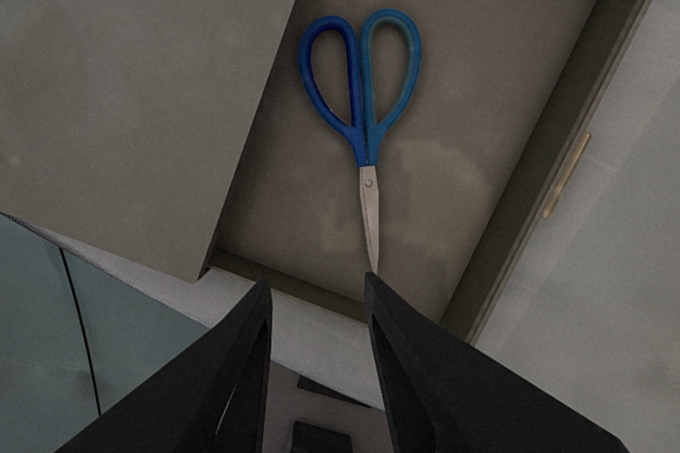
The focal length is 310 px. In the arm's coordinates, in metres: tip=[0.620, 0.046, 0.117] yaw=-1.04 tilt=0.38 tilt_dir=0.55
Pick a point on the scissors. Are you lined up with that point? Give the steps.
Scissors: pixel (359, 147)
Spot straight below the gripper: (316, 241)
Gap right in the picture ≈ 0.029 m
Gap up in the picture ≈ 0.055 m
Picture right, in the arm's axes = (cos(yaw), sin(yaw)) = (cos(-1.04), sin(-1.04)) = (0.506, -0.862)
Picture up, in the arm's axes = (-sin(yaw), cos(yaw)) = (0.862, 0.506)
Move = gap right * picture right + gap up * picture up = 0.029 * (0.506, -0.862) + 0.055 * (0.862, 0.506) = (0.062, 0.003) m
New position = tip + move = (0.620, 0.046) + (0.062, 0.003) = (0.682, 0.049) m
Length of the move = sqrt(0.062^2 + 0.003^2) = 0.062 m
Lined up (within 0.02 m)? 0.062 >= 0.02, so no
